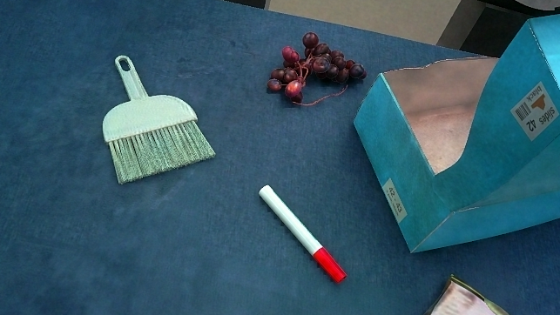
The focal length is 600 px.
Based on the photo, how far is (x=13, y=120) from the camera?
715 mm

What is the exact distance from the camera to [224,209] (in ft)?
2.31

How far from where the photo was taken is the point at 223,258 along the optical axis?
0.67 metres

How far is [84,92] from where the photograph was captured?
758 millimetres

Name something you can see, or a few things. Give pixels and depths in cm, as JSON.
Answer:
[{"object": "light green hand broom", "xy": [173, 109], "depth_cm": 76.0}, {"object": "blue shoebox", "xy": [445, 138], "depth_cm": 82.6}]

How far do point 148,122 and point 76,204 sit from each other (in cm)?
13.7

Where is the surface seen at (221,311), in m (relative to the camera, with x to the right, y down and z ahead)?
(-0.061, 0.162, 0.634)

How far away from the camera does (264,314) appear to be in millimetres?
641

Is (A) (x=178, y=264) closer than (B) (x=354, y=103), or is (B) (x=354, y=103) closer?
(A) (x=178, y=264)

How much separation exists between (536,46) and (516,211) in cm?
27.0

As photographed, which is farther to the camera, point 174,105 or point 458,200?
point 174,105

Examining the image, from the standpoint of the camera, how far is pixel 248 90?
2.662 feet

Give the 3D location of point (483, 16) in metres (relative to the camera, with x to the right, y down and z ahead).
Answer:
(0.345, -0.240, 1.031)

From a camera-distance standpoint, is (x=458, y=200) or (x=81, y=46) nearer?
(x=458, y=200)

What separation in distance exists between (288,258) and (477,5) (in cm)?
63.1

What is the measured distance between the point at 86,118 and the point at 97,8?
7.73 inches

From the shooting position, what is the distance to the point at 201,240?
26.59 inches

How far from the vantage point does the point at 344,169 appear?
0.77 m
